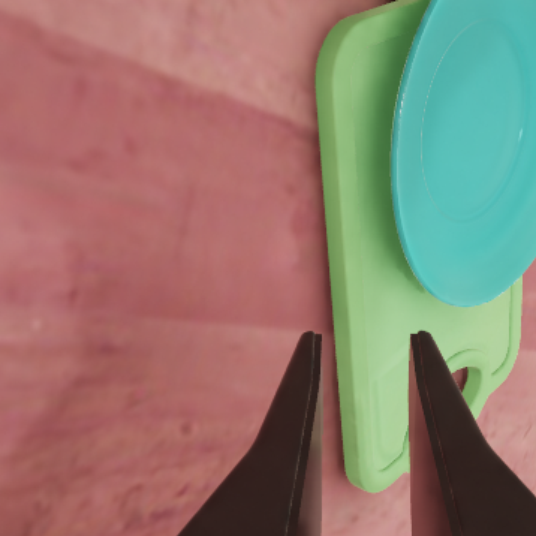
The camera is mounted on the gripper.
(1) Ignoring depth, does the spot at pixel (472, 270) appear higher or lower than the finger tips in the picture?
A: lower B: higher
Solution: B
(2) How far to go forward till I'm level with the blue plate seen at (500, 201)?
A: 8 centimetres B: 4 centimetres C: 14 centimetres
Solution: C
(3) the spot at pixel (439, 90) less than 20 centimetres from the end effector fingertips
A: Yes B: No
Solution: A
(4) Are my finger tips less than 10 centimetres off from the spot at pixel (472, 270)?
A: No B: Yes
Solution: A
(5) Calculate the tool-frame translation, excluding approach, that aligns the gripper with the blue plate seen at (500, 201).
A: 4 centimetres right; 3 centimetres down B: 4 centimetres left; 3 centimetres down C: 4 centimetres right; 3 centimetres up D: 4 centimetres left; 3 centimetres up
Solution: A
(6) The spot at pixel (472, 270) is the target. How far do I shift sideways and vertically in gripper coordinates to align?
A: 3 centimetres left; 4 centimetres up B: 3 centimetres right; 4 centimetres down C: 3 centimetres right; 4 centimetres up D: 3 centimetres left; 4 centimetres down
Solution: B
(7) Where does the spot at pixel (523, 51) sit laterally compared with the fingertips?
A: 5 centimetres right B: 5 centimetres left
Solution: A
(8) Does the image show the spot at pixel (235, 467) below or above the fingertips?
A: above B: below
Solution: B
